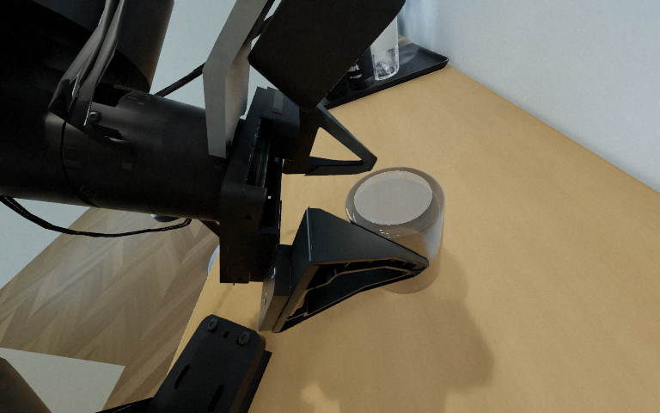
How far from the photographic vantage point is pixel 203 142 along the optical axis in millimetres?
88

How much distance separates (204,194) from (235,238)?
0.03 m

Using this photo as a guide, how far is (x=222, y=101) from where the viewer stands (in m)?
0.07

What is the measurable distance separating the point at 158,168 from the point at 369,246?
0.09 metres

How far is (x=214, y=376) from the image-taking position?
15.8 centimetres

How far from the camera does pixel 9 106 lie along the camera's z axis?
6.9 centimetres

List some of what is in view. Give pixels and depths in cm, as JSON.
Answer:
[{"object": "black tray", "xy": [418, 63], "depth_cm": 52.5}]

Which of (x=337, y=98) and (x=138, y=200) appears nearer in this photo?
(x=138, y=200)

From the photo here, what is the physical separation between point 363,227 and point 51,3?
14.3 centimetres

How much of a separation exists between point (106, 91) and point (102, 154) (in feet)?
0.11

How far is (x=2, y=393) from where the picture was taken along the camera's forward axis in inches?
2.99

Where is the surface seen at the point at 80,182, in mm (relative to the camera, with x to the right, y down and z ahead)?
(-94, -9, 79)

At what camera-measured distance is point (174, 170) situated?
3.33 inches

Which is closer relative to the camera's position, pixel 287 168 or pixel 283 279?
pixel 283 279

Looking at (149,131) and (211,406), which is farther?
(211,406)

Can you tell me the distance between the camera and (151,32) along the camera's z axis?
0.11 m

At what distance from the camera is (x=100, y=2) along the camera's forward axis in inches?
3.42

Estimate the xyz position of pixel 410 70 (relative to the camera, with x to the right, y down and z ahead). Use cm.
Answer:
(19.5, -33.1, 51.0)
